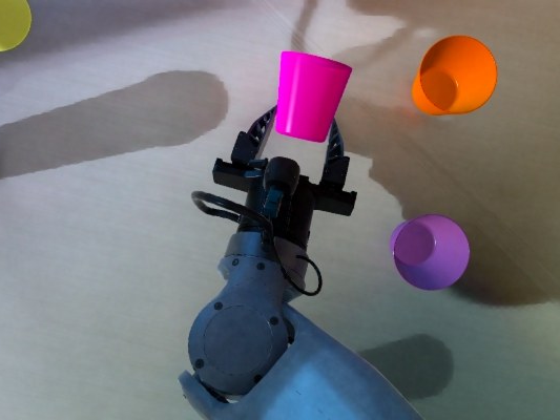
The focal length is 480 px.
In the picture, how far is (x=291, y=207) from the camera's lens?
43.0 cm

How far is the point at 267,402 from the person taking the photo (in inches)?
12.80

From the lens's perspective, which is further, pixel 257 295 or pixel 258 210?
pixel 258 210

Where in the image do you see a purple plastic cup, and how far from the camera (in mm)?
[441, 248], 536 mm

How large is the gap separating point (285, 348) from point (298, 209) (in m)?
0.129

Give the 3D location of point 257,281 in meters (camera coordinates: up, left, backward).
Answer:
(-0.059, 0.018, -0.393)

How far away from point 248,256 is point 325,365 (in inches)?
4.62

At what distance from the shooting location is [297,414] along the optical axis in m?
0.312

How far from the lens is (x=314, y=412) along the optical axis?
0.309m

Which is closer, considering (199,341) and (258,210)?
(199,341)

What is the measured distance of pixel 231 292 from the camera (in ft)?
1.267

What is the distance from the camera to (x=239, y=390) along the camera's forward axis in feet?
1.157

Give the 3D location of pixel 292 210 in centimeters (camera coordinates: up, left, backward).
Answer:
(0.0, -1.1, -43.5)

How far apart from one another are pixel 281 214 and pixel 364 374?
0.507 feet

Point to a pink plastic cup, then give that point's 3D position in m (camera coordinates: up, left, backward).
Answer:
(308, 75), at (0.133, -0.028, -0.472)

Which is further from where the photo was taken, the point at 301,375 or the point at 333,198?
the point at 333,198

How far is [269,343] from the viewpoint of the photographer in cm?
36.6

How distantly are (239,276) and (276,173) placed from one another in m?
0.091

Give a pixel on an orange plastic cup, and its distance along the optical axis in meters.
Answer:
[462,88], 0.535 meters

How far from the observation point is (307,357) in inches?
13.35
